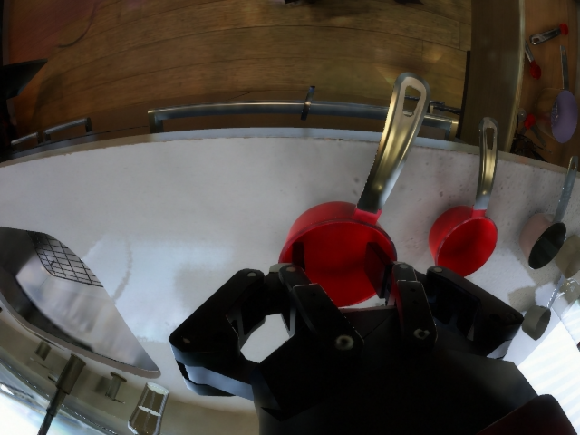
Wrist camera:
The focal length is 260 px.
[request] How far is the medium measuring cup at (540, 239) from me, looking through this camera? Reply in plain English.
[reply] Depth: 20.0 cm.
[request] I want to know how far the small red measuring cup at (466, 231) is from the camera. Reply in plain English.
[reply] I'd estimate 20.2 cm.
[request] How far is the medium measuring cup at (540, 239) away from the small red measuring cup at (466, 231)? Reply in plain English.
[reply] About 12.7 cm.
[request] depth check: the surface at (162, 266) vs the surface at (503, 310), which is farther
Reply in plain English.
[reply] the surface at (162, 266)
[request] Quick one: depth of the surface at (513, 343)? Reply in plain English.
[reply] Its depth is about 32.7 cm.
